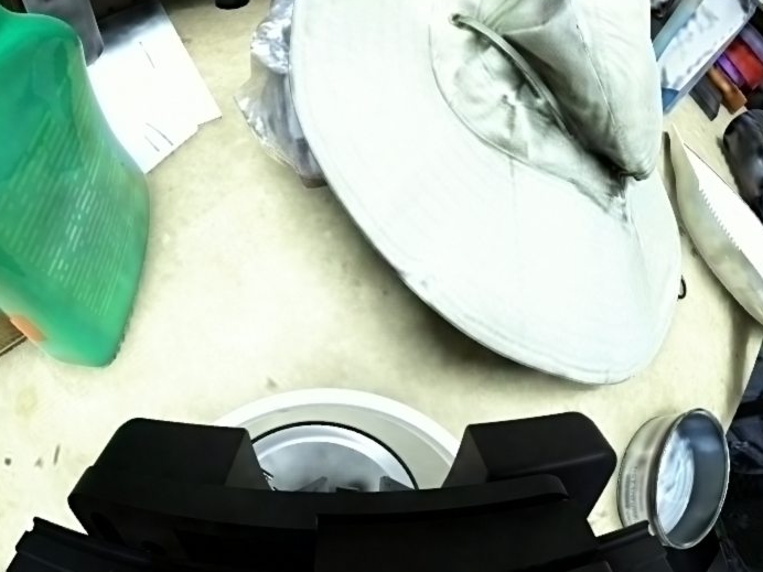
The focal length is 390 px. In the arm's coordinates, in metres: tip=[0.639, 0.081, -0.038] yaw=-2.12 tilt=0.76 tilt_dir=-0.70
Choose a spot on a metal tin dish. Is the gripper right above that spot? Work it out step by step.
Metal tin dish: at (684, 446)
Going straight down, the gripper lands at: (348, 480)
Error right in the image ≈ 0.233 m
Error up in the image ≈ -0.018 m (as if seen from straight overhead; perspective puts the point's pixel above the landing spot)
Image right, in the arm's axes = (cos(yaw), sin(yaw)) = (cos(-2.12), sin(-2.12)) = (-0.522, -0.853)
Image up, in the arm's axes = (-sin(yaw), cos(yaw)) = (0.853, -0.522)
Move = error right · image right + error up · image up = 0.233 · (-0.522, -0.853) + (-0.018) · (0.853, -0.522) = (-0.137, -0.189) m
Goal = tip + move = (0.639, 0.081) + (-0.137, -0.189) = (0.502, -0.108) m
Distance to move = √((-0.137)² + (-0.189)²) = 0.233 m
Lined up (within 0.02 m)? 0.233 ≥ 0.02, so no
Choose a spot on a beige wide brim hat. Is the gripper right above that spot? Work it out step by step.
Beige wide brim hat: at (482, 123)
Going straight down, the gripper lands at: (348, 480)
Error right in the image ≈ 0.063 m
Error up in the image ≈ 0.163 m
Image right, in the arm's axes = (cos(yaw), sin(yaw)) = (cos(-2.12), sin(-2.12)) = (-0.522, -0.853)
Image up, in the arm's axes = (-sin(yaw), cos(yaw)) = (0.853, -0.522)
Move = error right · image right + error up · image up = 0.063 · (-0.522, -0.853) + 0.163 · (0.853, -0.522) = (0.106, -0.139) m
Goal = tip + move = (0.639, 0.081) + (0.106, -0.139) = (0.745, -0.058) m
Distance to move = √(0.106² + (-0.139)²) = 0.175 m
Lined up (within 0.02 m)? 0.175 ≥ 0.02, so no
